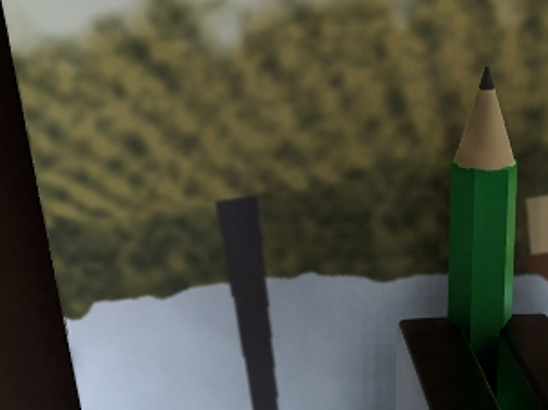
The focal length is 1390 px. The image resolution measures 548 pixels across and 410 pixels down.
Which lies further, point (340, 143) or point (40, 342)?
point (40, 342)

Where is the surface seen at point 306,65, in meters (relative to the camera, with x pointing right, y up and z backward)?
(0.004, 0.017, -0.168)

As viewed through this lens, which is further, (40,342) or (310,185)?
(40,342)

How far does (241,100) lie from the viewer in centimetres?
16.9

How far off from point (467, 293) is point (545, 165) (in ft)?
0.070

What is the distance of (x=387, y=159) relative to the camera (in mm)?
172

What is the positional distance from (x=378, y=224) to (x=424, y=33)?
2.5 centimetres

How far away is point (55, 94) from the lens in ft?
0.548

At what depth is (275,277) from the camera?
0.576ft

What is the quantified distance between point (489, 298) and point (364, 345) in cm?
2.2

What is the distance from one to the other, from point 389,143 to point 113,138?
34 millimetres

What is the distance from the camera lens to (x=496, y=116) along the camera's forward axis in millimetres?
159

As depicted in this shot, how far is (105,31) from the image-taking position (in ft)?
0.542

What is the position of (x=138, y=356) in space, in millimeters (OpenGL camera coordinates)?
(-17, -19, -178)

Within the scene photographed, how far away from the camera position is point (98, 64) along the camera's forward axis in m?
0.166

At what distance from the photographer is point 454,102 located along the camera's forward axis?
17.0 cm
